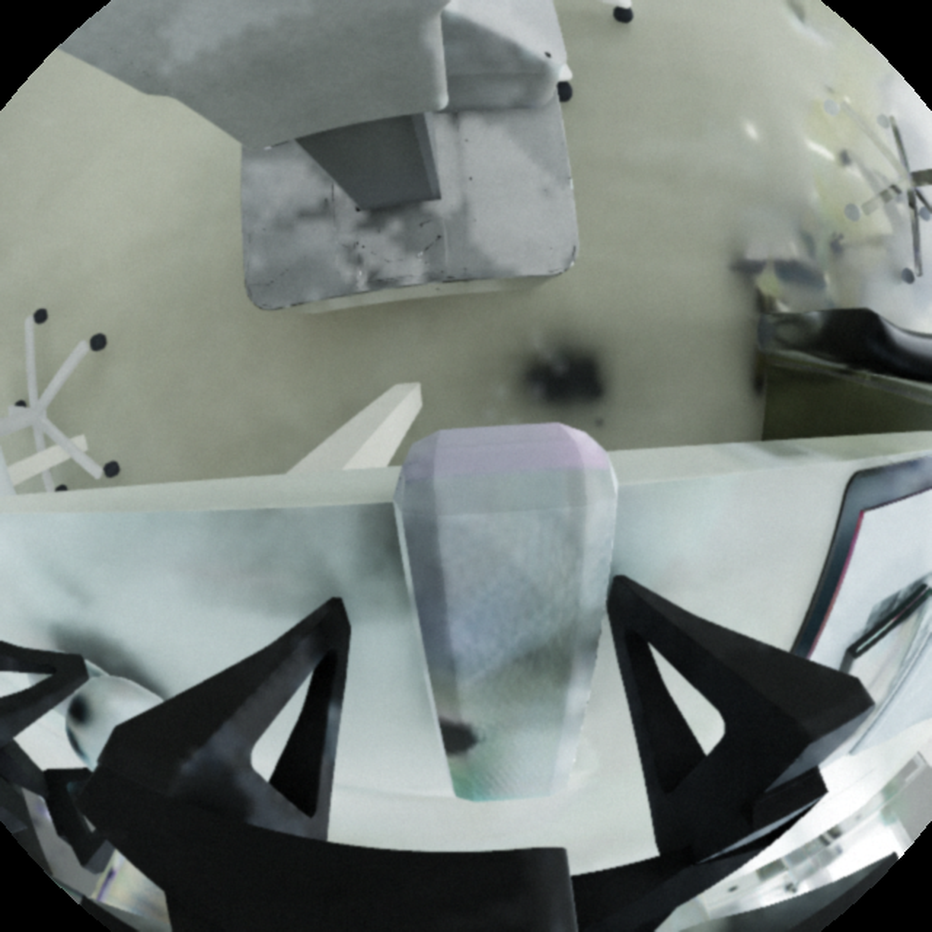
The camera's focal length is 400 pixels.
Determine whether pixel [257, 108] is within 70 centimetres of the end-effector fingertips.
yes
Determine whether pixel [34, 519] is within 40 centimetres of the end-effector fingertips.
yes
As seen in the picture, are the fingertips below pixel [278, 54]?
yes
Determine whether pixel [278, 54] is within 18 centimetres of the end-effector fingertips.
no
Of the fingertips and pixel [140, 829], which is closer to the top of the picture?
the fingertips
